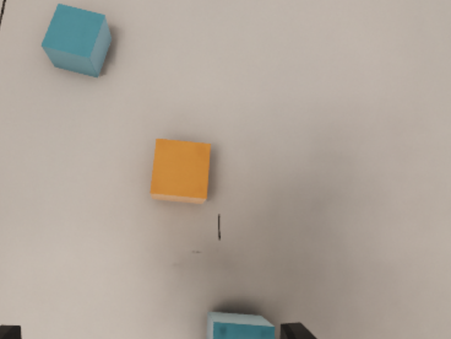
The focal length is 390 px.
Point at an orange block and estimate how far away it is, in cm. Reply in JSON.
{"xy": [170, 177], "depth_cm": 28.0}
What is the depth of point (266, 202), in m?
0.316
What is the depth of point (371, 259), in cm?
30.5
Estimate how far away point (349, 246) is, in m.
0.308
